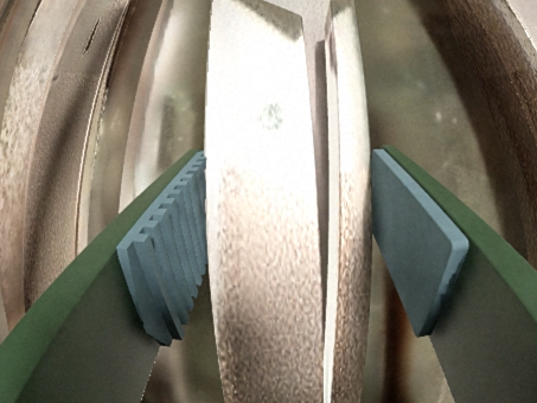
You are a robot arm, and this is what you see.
Question: Give the horizontal offset in the image from the fingertips to the metal profile at (52, 178). Don't use digits.
Answer: One hundred three millimetres left

Question: How far is the metal profile at (52, 178) beyond where the jaws currently end, along the gripper axis? Don't use digits.
Answer: Thirteen millimetres

